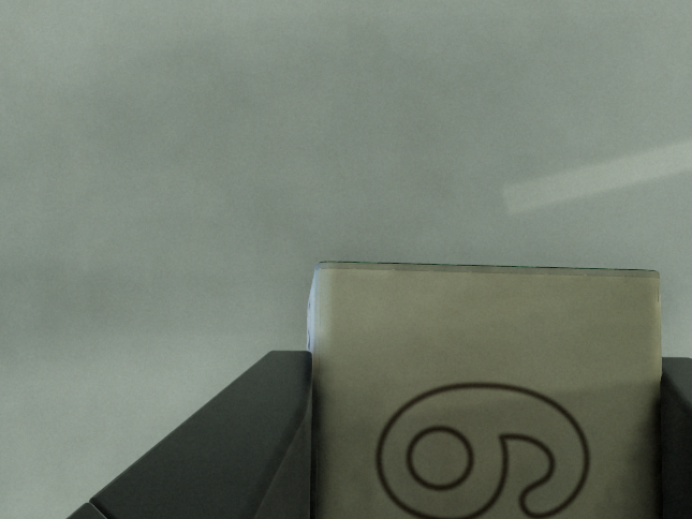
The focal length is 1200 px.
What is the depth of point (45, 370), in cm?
16.8
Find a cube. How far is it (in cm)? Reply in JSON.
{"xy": [553, 419], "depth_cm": 10.0}
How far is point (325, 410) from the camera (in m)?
0.098
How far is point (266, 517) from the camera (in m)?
0.079
